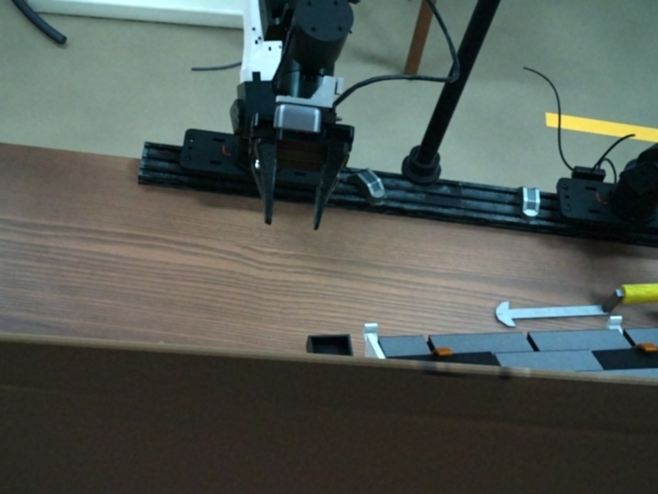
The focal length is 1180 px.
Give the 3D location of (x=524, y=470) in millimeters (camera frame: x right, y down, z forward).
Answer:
(88, 100, 529)

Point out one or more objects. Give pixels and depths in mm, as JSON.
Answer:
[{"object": "brown strip", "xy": [420, 32], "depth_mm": 2731}]

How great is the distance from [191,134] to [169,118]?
3.779ft

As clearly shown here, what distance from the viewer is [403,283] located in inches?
58.56

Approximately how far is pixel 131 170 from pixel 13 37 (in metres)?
1.359

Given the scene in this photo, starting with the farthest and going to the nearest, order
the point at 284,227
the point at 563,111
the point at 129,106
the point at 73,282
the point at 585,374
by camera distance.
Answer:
the point at 563,111
the point at 129,106
the point at 284,227
the point at 73,282
the point at 585,374

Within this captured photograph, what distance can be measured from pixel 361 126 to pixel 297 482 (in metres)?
2.224

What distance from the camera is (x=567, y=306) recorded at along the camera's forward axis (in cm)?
150.2

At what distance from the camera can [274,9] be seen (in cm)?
121.3

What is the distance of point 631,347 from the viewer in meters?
1.269

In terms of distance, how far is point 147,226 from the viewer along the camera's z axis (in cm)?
148.8

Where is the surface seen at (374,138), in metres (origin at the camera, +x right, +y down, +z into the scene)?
(0.105, -0.250, 2.712)

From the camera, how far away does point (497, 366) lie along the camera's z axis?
0.469 metres

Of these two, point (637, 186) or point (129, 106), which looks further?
point (129, 106)

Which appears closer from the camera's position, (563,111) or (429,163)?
(429,163)

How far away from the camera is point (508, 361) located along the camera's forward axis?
3.965ft

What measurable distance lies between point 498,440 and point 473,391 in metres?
0.042

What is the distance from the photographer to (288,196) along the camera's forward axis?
1.537 m
